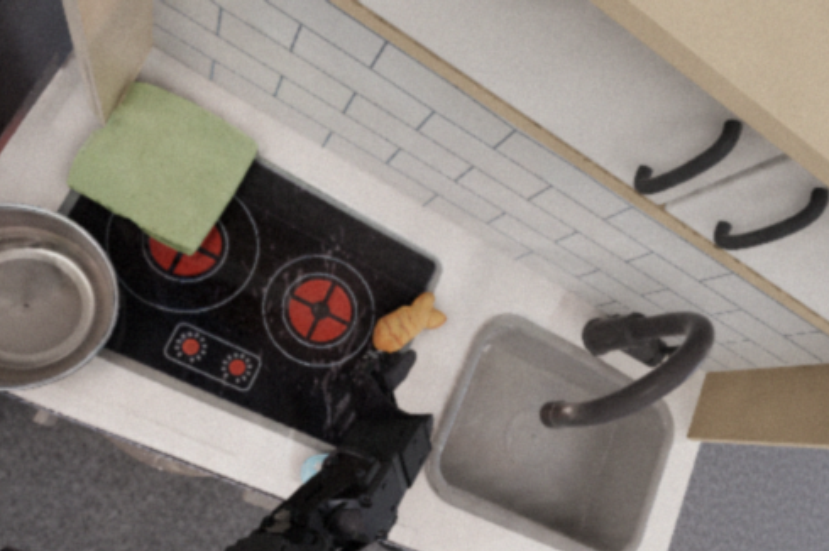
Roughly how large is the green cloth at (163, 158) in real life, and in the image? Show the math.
True span ≈ 10.5 cm
Edges: (128, 217), (197, 104)
Apparent span = sqrt((197 - 128)^2 + (217 - 104)^2) = 132 px
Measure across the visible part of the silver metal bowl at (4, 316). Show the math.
True span ≈ 11.9 cm
Edges: (31, 204), (31, 388)
Apparent span = 388 - 204 = 184 px
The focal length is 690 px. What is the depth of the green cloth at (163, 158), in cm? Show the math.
Depth = focal length * true span / apparent span = 690 * 10.5 / 132 = 54.9 cm
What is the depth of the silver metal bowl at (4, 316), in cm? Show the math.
Depth = focal length * true span / apparent span = 690 * 11.9 / 184 = 44.6 cm
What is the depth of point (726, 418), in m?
0.68
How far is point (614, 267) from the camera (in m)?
0.59
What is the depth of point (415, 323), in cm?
58.0
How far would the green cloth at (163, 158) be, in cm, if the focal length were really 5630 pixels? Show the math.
Depth = focal length * true span / apparent span = 5630 * 10.5 / 132 = 447.8 cm
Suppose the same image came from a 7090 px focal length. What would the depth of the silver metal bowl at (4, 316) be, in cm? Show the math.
Depth = focal length * true span / apparent span = 7090 * 11.9 / 184 = 458.5 cm
